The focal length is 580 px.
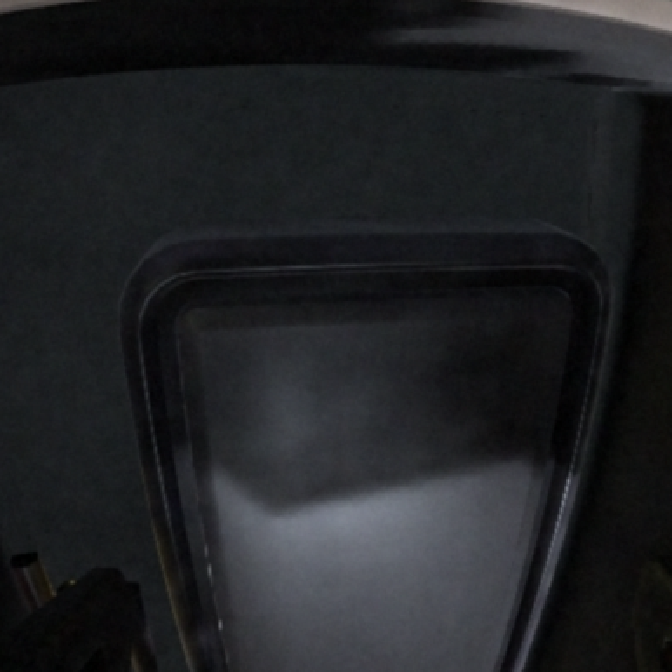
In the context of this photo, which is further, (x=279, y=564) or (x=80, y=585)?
(x=279, y=564)

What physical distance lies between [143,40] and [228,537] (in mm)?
85

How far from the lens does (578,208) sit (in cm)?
10.9

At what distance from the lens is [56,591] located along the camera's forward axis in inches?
5.02

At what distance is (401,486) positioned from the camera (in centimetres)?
10.5

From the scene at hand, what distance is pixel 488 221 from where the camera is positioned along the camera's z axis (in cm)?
10.1

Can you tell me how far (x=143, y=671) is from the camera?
0.442 feet

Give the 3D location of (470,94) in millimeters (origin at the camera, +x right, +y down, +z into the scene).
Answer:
(24, -44, 98)

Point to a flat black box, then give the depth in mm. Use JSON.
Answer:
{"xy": [373, 580], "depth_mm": 113}

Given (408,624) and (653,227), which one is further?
(408,624)

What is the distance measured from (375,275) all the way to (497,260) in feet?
0.066

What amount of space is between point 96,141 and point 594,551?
13.8 cm

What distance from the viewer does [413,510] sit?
0.107 meters

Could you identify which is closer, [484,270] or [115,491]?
[484,270]

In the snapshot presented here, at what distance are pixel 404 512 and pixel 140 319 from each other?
0.060 metres

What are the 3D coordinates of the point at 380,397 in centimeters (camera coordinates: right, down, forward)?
(0.7, 1.0, 9.7)

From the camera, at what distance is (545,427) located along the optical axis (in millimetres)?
105

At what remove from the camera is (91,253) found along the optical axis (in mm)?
100
